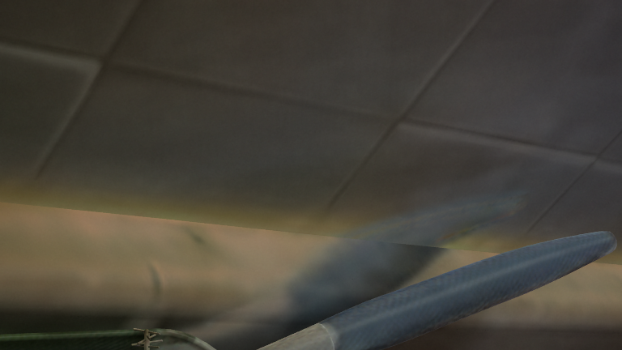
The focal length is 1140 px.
Estimate how far from the lens point (460, 287) is. Estimated at 341 mm.
distance from point (402, 313) to point (400, 328)? approx 4 mm
the depth at point (204, 343)? Roughly 321 mm from the viewpoint.
What is the distance between the camera and point (73, 336)? The camera is 296 mm from point (73, 336).
distance from point (329, 321) to point (73, 336)? About 73 mm apart.
Estimate how far from the lens point (329, 321) is. That's 324 mm.
